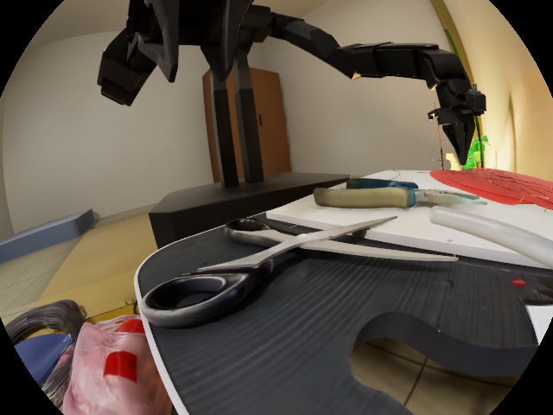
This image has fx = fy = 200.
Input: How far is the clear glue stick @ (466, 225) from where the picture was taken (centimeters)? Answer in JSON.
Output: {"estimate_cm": 8}
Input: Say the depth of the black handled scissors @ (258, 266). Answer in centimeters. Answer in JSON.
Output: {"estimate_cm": 9}
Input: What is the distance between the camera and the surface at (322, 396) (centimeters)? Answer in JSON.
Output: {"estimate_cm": 3}
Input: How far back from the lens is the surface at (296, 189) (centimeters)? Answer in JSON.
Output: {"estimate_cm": 50}
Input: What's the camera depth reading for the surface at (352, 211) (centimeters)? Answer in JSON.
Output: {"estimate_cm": 16}
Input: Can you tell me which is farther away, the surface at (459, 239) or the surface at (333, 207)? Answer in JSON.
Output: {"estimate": "surface at (333, 207)"}
